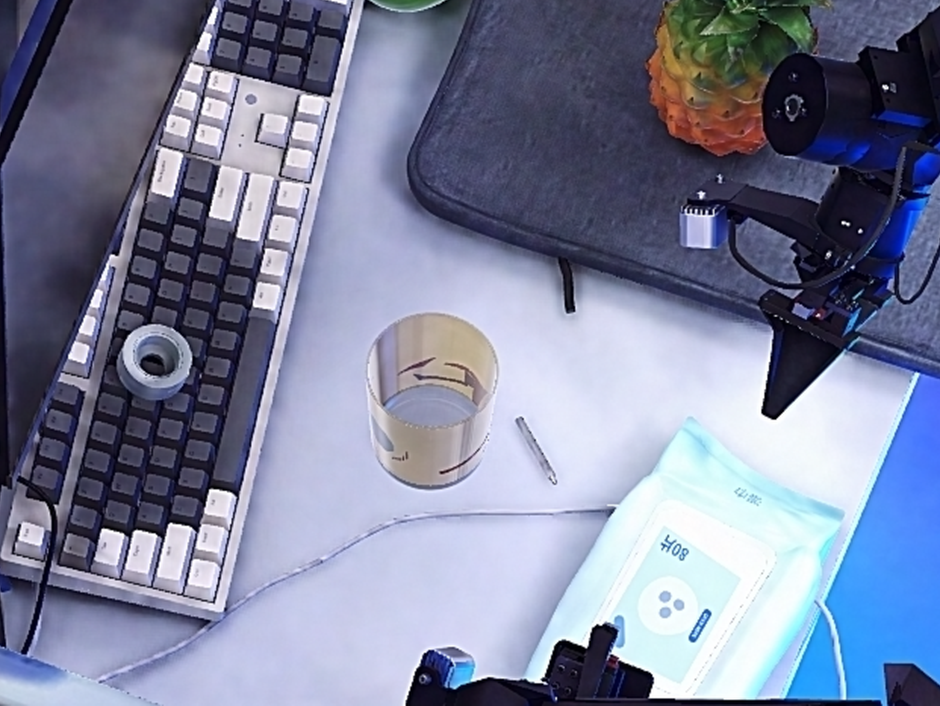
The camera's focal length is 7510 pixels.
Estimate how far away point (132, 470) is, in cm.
450.5
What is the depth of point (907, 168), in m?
4.425
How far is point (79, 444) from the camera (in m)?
4.511
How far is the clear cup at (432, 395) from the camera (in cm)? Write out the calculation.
True size ~ 11.2 cm
Opposite edges: (432, 312), (432, 490)
Apparent size = 490 - 312 = 178 px
Depth = focal length * true size / apparent size = 7510 * 11.2 / 178 = 472.5 cm
